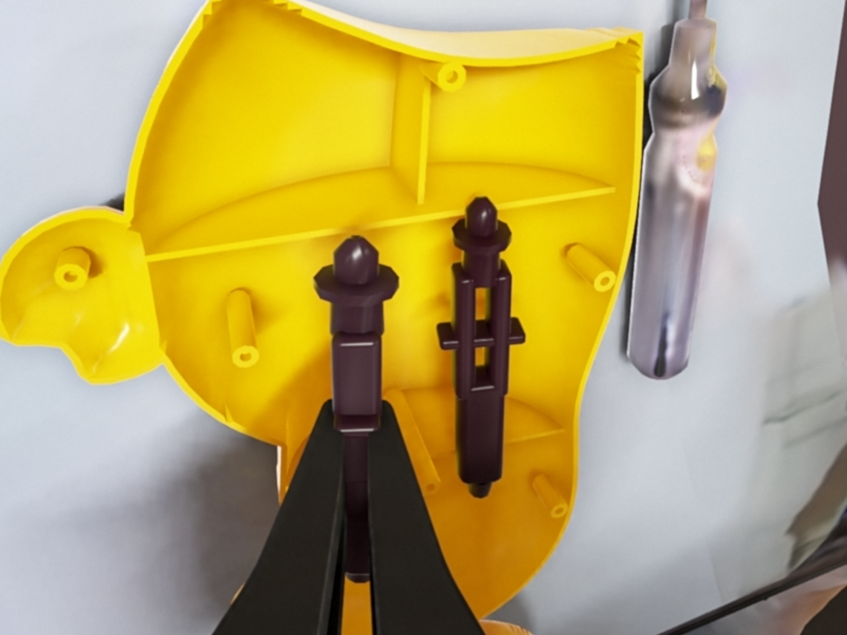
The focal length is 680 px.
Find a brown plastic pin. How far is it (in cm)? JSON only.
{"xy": [478, 461], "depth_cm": 13.2}
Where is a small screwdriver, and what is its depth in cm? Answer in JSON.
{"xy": [673, 205], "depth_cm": 14.0}
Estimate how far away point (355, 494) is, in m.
0.105
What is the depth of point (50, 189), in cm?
11.8
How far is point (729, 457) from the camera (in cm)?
20.8
